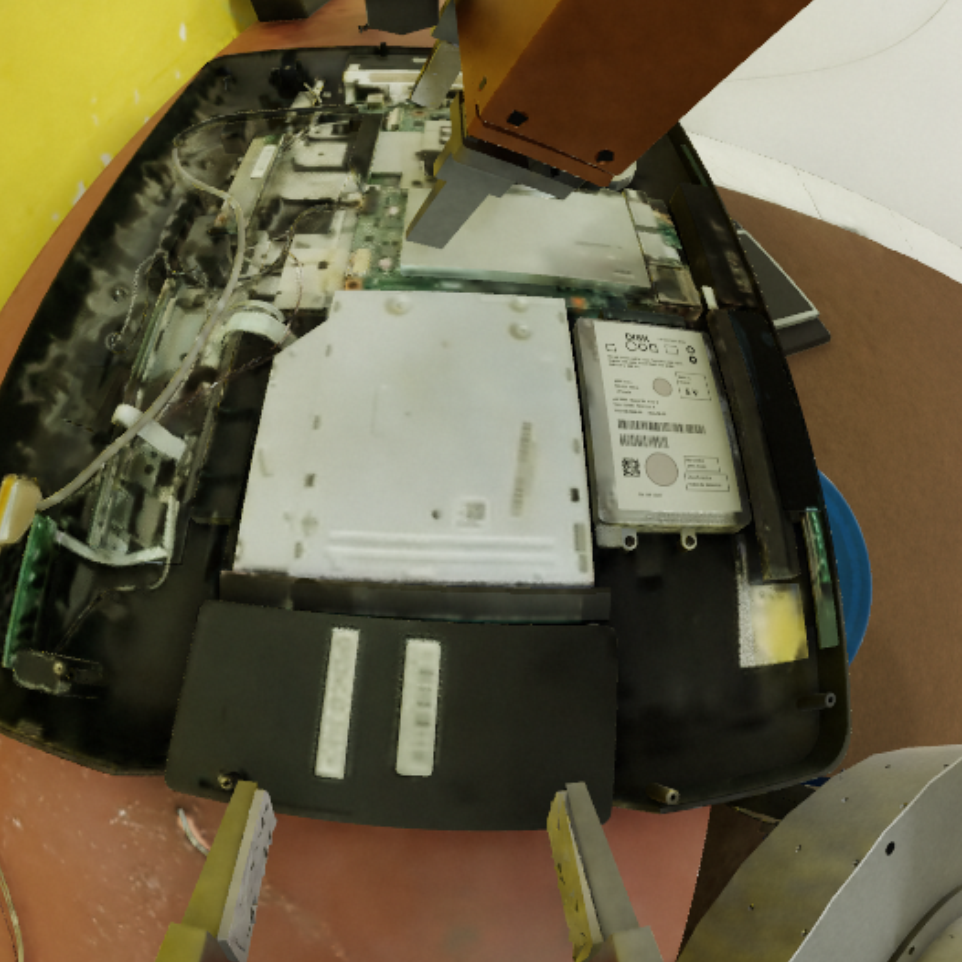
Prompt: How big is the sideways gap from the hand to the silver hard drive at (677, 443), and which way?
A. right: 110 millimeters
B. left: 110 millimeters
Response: A

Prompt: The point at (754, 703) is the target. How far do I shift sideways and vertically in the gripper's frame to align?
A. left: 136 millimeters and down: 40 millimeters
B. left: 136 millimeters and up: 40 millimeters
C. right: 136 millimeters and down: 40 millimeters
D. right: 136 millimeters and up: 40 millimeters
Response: C

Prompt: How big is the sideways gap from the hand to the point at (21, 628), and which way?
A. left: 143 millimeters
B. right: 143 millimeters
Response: A

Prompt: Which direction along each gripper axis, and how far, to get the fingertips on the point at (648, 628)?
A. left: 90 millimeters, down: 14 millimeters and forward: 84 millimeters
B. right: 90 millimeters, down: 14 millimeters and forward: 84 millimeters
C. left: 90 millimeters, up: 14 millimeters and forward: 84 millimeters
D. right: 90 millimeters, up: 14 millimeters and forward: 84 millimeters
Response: B

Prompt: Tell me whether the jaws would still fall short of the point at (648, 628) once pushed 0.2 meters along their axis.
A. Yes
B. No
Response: B

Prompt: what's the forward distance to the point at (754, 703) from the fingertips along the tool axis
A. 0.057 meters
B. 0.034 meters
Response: A

